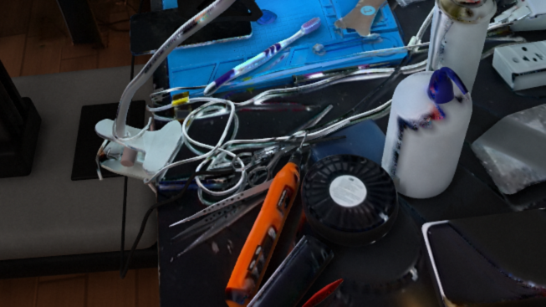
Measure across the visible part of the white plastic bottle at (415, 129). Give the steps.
Physical span ≈ 7.2 cm
Edges: (388, 125), (464, 138)
Apparent span = √((464 − 388)² + (138 − 125)²) = 77 px
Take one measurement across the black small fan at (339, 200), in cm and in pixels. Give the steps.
Physical span ≈ 9.4 cm
Edges: (301, 200), (398, 200)
Apparent span = 398 − 301 = 97 px
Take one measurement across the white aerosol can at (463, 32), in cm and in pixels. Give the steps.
Physical span ≈ 5.2 cm
Edges: (432, 23), (484, 39)
Apparent span = √((484 − 432)² + (39 − 23)²) = 54 px
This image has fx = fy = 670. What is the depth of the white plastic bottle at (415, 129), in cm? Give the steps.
Distance = focal length × physical span ÷ apparent span = 670 × 7.2 ÷ 77 = 62.6 cm
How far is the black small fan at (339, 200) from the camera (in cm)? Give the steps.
Distance = focal length × physical span ÷ apparent span = 670 × 9.4 ÷ 97 = 64.9 cm
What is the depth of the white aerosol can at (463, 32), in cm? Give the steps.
Distance = focal length × physical span ÷ apparent span = 670 × 5.2 ÷ 54 = 64.5 cm
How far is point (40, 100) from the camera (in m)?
1.573
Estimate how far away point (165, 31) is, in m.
0.886
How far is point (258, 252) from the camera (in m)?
0.640
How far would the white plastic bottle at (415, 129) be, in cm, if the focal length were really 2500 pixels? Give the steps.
Distance = focal length × physical span ÷ apparent span = 2500 × 7.2 ÷ 77 = 233.8 cm
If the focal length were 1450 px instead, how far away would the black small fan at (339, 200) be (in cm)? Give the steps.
Distance = focal length × physical span ÷ apparent span = 1450 × 9.4 ÷ 97 = 140.5 cm
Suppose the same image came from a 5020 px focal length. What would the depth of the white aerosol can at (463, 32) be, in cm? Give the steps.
Distance = focal length × physical span ÷ apparent span = 5020 × 5.2 ÷ 54 = 483.4 cm
